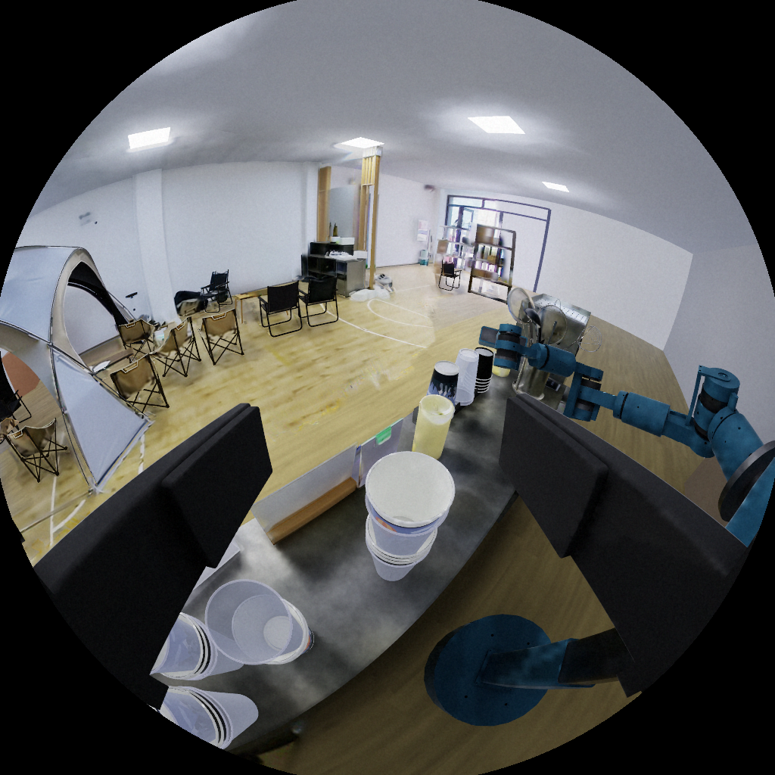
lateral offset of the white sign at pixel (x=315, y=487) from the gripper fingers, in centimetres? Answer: Left: 11.9 cm
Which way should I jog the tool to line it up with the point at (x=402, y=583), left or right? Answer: Right
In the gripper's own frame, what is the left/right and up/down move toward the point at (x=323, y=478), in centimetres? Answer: Left: 10.4 cm, down: 24.0 cm
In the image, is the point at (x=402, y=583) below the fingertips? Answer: Yes
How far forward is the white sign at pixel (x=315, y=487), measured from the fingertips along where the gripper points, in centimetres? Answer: 31.5 cm
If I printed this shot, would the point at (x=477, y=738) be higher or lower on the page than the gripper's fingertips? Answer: Lower
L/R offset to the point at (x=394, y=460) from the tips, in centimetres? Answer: Right: 1.2 cm
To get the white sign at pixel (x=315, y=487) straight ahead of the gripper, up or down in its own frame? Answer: Down
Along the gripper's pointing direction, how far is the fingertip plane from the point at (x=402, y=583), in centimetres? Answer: 20.9 cm
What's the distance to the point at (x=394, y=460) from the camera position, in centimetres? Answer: 29.9 cm
